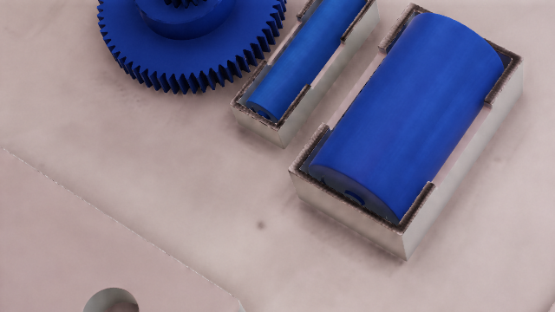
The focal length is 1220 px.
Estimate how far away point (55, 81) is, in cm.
40.9
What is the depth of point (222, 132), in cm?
39.0
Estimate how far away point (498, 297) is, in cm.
35.1
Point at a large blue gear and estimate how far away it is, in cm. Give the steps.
Location: (252, 25)
Opposite edges: (107, 47), (269, 47)
Size in the image = 269 - 107 = 162 px
True size ≈ 5.3 cm
Distance = focal length × true size / size in the image = 1220 × 5.3 / 162 = 39.9 cm
